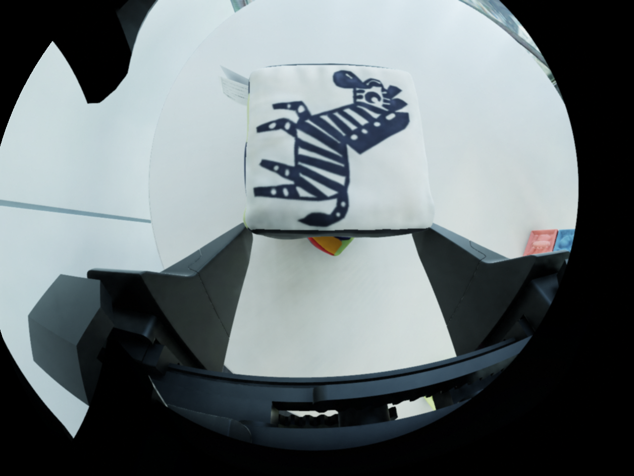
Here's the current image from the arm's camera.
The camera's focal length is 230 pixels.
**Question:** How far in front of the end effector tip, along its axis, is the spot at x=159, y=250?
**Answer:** About 3.9 in

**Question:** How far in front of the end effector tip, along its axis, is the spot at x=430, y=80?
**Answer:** About 9.0 in

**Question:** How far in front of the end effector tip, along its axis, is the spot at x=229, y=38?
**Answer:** About 11.2 in

